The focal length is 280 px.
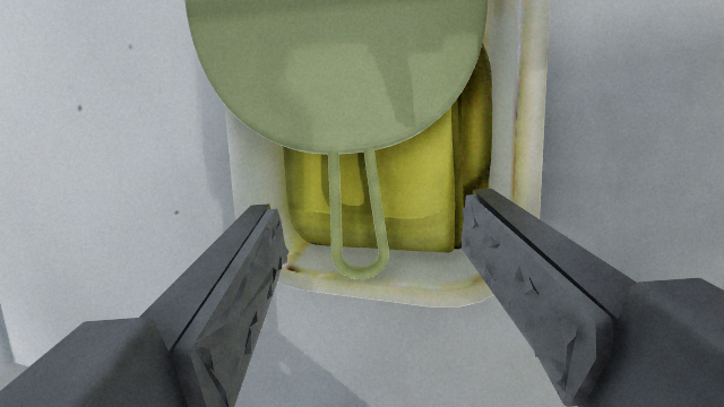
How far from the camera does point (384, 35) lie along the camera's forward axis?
107mm

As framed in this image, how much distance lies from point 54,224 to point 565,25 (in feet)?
1.42

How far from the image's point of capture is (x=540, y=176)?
9.0 cm

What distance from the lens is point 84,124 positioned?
9.59 inches

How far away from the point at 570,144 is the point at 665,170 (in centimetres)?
3.7

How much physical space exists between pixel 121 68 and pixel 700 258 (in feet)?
1.21

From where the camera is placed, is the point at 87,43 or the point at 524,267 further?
the point at 87,43

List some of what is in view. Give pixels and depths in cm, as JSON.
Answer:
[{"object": "pale green hand brush", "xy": [386, 53], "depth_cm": 10.7}]

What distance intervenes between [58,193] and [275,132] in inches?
11.93

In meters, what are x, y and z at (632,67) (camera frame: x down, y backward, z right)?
(-0.058, -0.120, 0.115)

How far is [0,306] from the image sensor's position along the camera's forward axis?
340 mm

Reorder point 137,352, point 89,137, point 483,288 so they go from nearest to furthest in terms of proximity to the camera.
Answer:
point 137,352 < point 483,288 < point 89,137

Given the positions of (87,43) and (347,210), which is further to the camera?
(87,43)

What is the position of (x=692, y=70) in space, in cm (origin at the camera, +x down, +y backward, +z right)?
(-5.3, -11.4, 13.3)

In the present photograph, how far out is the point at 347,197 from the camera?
0.14 metres

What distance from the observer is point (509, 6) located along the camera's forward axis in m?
0.10

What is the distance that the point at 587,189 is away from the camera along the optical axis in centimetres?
13.1

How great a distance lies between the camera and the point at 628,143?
124 mm
